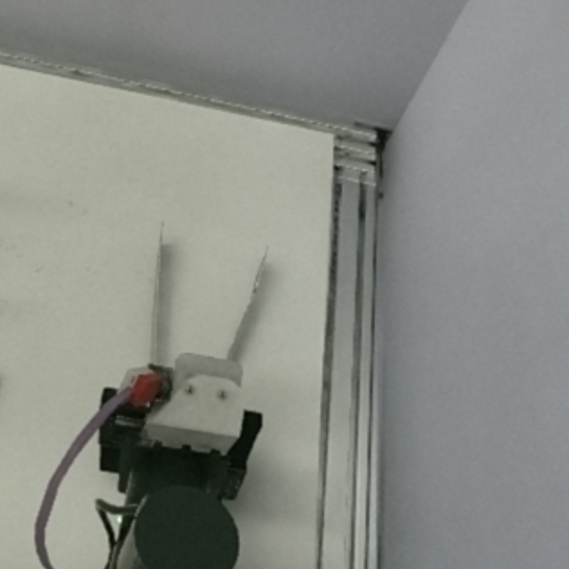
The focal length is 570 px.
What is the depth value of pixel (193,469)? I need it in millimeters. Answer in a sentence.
I'd say 377 mm.
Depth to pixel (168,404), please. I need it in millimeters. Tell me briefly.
Close to 330 mm.
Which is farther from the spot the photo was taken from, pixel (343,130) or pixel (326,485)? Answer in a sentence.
Pixel (343,130) is further.
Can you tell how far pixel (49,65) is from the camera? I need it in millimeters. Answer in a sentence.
It's roughly 708 mm from the lens.
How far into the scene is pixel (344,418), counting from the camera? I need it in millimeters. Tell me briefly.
Roughly 562 mm.
